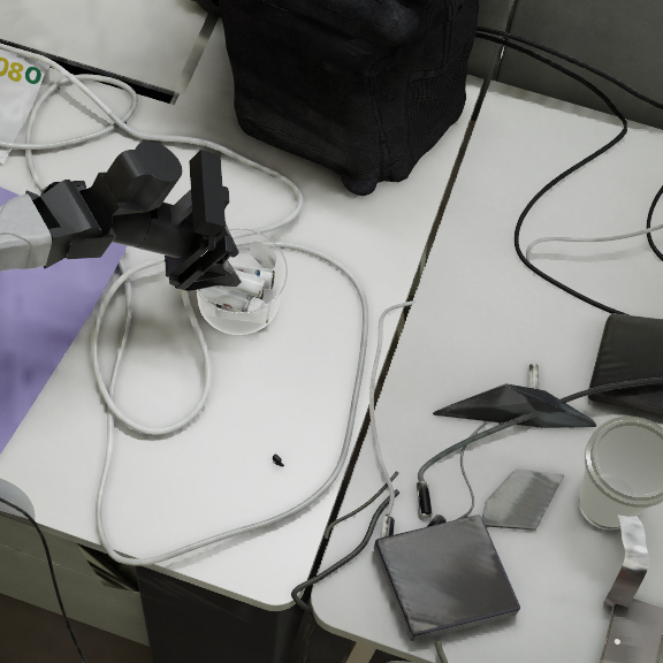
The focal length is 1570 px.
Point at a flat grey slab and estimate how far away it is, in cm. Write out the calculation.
Pixel: (520, 512)
Opposite edges: (490, 495), (550, 504)
Size in the image = sqrt((550 - 490)^2 + (504 - 495)^2) = 61 px
Actual size ≈ 6.8 cm
Depth = focal length * actual size / size in the image = 1570 * 6.8 / 61 = 175.0 cm
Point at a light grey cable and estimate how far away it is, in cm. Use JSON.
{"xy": [214, 539], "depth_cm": 175.3}
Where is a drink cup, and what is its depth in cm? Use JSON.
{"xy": [624, 492], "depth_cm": 165.2}
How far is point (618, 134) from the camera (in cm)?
201.3
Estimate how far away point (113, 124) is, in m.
2.014
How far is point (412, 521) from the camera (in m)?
1.787
